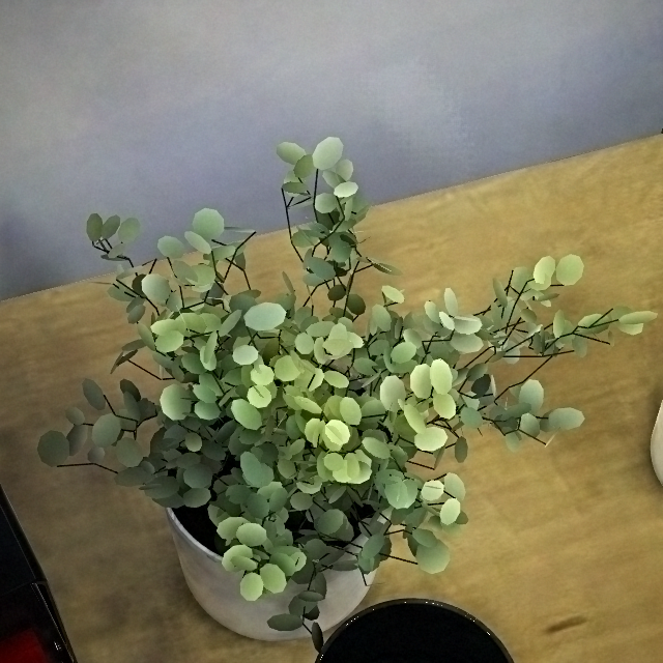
Guess how far the green plant @ x=280, y=438 is from the lens. Answer: 555 mm
How much more remote from the camera is point x=85, y=469 than point x=268, y=525? Answer: 167 mm
Point x=454, y=223 is how far from the camera? Answer: 815 mm
Tell me how far into the scene point x=30, y=145 sits, measured from the camera. Answer: 771 mm
Guess how far point x=40, y=97 is from the lens. Answer: 747 mm
So is point x=376, y=236 further from the camera than 500 mm, would you say? Write 1 for yes and 0 for no. Answer: 1
Please tell me the depth of point x=277, y=212 as seen from the camera. Answer: 883 mm
I need the actual distance from the green plant @ x=280, y=438 to point x=30, y=145, not the on-screen one. Answer: 284 mm
